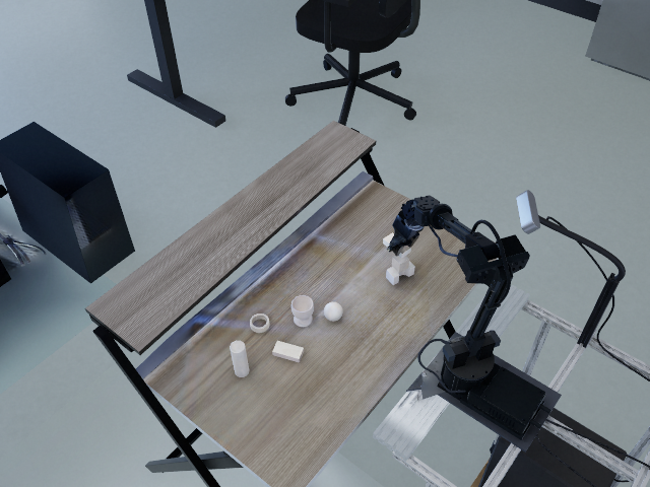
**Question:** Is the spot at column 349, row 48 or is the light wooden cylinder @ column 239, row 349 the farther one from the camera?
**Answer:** My answer is the spot at column 349, row 48.

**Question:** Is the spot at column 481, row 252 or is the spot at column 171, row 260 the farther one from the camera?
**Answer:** My answer is the spot at column 171, row 260.

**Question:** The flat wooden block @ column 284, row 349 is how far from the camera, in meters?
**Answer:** Estimated at 1.38 meters.

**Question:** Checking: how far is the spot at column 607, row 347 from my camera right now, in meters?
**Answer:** Roughly 1.42 meters.

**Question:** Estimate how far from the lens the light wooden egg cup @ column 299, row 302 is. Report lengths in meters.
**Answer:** Its depth is about 1.43 meters.

